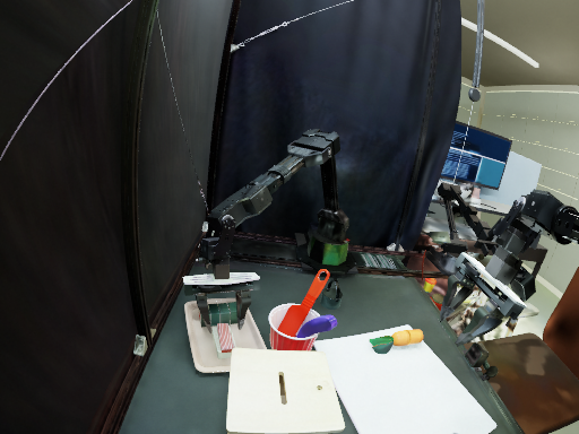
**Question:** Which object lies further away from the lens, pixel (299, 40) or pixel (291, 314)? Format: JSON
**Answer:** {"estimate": "pixel (299, 40)"}

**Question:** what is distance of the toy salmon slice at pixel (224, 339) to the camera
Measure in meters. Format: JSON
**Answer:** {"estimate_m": 0.500}

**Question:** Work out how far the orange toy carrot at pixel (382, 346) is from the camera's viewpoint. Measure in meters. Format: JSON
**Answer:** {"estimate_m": 0.553}

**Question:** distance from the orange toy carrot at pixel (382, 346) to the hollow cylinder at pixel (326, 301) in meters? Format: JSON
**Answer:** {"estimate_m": 0.197}

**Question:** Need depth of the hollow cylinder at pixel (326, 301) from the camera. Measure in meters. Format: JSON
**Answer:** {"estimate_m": 0.700}

